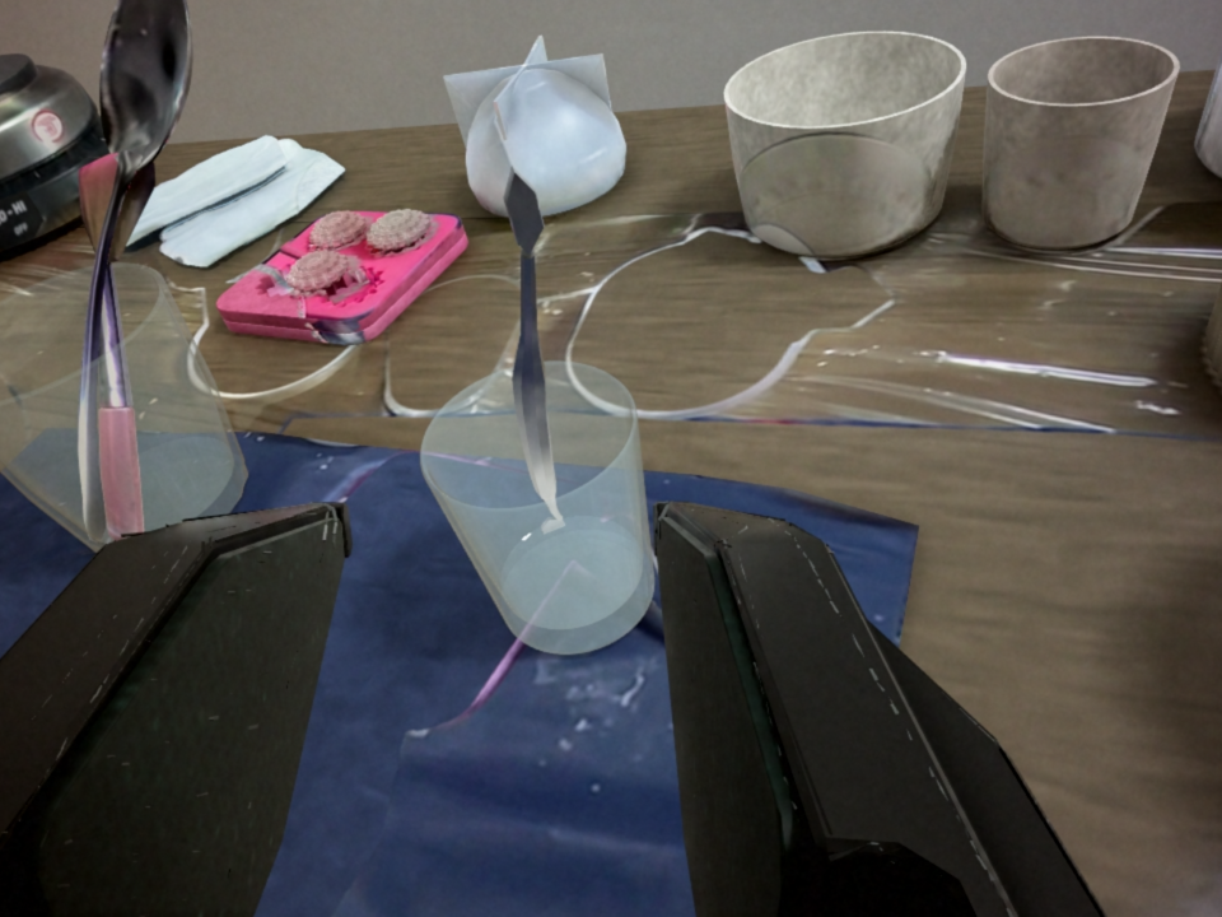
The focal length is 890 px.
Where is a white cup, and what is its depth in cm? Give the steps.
Pixel: (840, 168)
Endpoints: (733, 159), (957, 130)
Span in pixels = √((957 - 733)² + (159 - 130)²) = 226 px
Physical span ≈ 7.9 cm
Depth = focal length × physical span / span in pixels = 890 × 7.9 / 226 = 31.1 cm
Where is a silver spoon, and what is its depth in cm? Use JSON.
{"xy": [140, 27], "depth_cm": 27.1}
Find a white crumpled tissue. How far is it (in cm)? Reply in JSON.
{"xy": [261, 181], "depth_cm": 51.0}
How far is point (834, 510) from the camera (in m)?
0.250
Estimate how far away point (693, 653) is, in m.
0.066
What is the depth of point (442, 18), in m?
0.792
